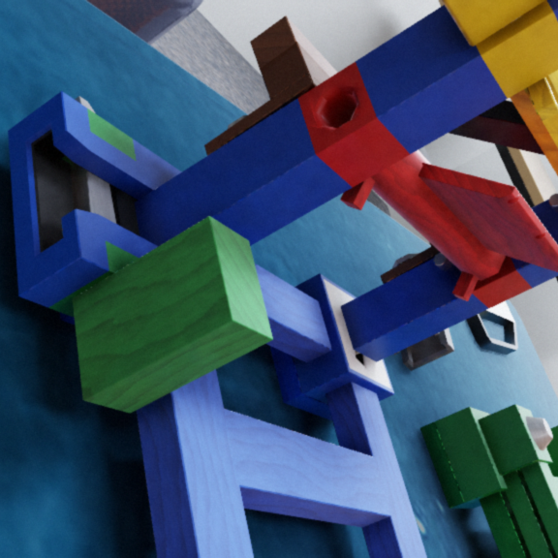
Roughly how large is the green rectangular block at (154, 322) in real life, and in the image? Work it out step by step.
Physical size ≈ 4.7 cm
Edge pixels: (79, 361), (256, 270)
Size in the image = sqrt((256 - 79)^2 + (361 - 270)^2) = 199 px
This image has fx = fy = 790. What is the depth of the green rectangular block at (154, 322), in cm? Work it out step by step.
Distance = focal length * physical size / size in the image = 790 * 4.7 / 199 = 18.7 cm
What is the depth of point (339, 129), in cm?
19.7
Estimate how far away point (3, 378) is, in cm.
18.7
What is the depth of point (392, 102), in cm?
19.1
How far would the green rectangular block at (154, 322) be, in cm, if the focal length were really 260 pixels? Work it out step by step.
Distance = focal length * physical size / size in the image = 260 * 4.7 / 199 = 6.1 cm
